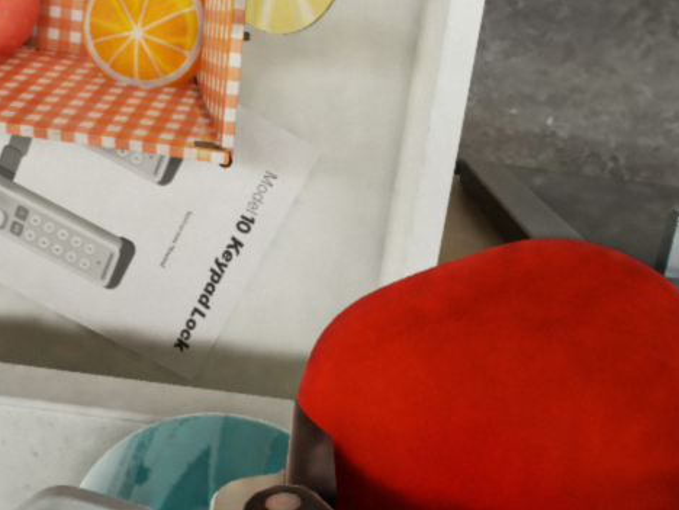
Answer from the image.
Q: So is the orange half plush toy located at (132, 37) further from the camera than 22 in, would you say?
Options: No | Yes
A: No
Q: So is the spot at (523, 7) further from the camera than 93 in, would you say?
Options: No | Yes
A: No
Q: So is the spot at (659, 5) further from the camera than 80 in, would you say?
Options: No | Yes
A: No
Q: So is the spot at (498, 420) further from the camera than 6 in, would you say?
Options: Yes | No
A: No
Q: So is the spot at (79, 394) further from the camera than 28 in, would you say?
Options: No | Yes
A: No
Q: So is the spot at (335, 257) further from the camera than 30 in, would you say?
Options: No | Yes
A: No
